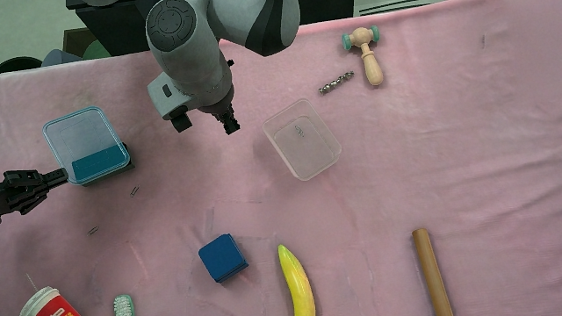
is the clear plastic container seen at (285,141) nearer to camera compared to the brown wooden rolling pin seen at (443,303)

no

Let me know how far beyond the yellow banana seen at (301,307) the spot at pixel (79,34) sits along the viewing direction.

Around 86.5 cm deeper.

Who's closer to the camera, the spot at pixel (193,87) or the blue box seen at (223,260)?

Should be the spot at pixel (193,87).

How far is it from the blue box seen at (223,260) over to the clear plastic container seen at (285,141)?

Roughly 27.0 cm.

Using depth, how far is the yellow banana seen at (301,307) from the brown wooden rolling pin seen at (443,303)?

24.8 cm

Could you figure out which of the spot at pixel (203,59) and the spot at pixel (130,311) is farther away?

I think the spot at pixel (130,311).

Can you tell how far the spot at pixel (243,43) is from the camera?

Estimated at 76.7 cm.

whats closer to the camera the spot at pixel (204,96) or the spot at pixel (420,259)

Closer: the spot at pixel (204,96)

